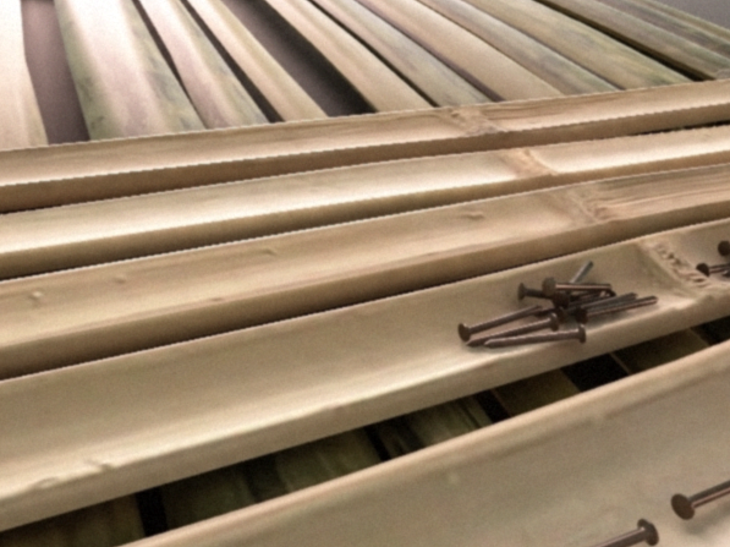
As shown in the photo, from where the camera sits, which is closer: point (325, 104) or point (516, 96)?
point (516, 96)

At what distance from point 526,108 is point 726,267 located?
0.329ft

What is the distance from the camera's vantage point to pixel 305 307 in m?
0.147

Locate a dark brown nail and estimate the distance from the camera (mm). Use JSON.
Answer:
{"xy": [466, 332], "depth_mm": 139}

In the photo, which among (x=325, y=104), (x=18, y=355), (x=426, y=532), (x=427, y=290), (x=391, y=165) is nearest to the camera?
(x=426, y=532)

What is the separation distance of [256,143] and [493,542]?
0.461ft

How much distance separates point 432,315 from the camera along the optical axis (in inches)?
5.77

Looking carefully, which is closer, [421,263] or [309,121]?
[421,263]

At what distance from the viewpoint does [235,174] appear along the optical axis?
7.34 inches

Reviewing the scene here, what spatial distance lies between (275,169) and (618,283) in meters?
0.100

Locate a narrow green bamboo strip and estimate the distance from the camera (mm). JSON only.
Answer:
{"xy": [265, 67], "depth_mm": 286}

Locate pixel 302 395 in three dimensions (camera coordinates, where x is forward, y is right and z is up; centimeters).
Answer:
(12.4, -1.2, -2.4)

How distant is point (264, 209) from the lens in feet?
0.570

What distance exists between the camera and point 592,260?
0.166m

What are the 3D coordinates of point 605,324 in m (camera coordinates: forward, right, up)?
(0.146, 0.054, -0.012)

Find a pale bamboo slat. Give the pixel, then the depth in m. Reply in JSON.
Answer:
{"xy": [62, 305], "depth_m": 0.135}

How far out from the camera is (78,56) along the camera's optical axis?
0.269 meters

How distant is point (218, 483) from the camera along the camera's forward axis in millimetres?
113

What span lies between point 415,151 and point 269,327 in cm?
9.6

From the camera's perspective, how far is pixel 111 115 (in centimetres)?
22.2
